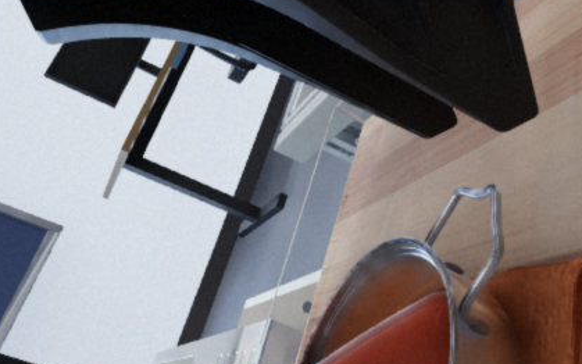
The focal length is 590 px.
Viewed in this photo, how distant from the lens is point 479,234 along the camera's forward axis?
212 millimetres

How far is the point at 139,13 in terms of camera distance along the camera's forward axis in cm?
15.9

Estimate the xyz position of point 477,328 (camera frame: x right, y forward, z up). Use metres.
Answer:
(0.048, 0.149, -0.038)

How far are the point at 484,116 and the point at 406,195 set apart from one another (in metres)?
0.150

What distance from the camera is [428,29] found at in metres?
0.129

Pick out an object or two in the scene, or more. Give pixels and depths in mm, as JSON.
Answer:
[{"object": "silver metal pot", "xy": [486, 342], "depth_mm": 150}]

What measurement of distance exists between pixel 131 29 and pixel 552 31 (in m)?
0.158

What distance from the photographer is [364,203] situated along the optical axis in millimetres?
330

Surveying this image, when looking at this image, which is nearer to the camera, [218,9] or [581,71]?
[218,9]

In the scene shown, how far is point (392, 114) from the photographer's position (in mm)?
174

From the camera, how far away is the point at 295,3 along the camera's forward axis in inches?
4.55

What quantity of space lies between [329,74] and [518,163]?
0.085 meters

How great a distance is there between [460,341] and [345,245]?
18.8 cm

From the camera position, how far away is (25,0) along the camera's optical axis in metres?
0.152

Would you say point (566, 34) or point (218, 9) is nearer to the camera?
point (218, 9)

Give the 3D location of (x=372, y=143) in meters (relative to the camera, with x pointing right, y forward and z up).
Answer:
(0.051, 0.358, 0.024)

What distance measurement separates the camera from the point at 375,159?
1.124 feet
